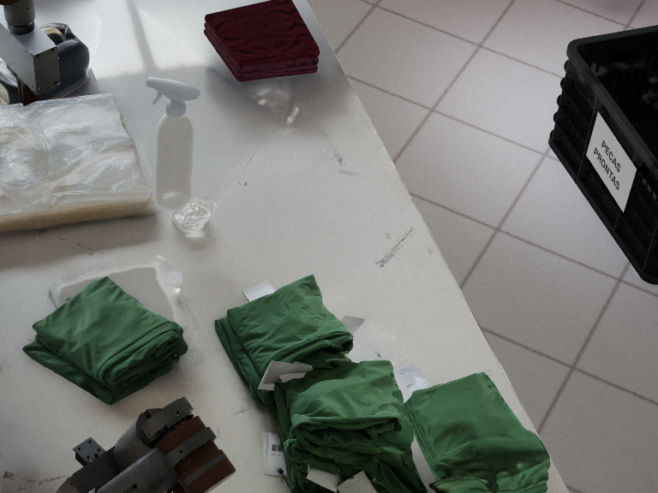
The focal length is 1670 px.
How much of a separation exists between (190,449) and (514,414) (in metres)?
0.74

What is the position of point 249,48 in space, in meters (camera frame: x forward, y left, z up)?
(2.920, 0.138, 0.346)

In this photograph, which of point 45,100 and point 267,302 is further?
point 45,100

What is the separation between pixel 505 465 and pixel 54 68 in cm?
96.7

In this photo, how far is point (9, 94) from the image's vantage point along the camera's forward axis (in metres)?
2.77

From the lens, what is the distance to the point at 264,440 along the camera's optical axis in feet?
7.80

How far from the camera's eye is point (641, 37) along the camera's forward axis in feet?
13.09

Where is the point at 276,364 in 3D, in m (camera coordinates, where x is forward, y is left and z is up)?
(2.354, 0.074, -0.166)

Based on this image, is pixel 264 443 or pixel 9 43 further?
pixel 9 43

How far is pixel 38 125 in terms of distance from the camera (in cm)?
272.7

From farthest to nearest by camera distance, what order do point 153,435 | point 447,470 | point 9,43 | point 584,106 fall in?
1. point 584,106
2. point 9,43
3. point 447,470
4. point 153,435

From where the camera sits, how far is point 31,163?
2666 mm

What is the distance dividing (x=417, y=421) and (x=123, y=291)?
48.9cm

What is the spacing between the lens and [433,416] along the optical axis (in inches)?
91.63

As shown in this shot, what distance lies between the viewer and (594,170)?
3.94 m

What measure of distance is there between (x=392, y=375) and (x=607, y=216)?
1652 mm

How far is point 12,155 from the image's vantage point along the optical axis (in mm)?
2679
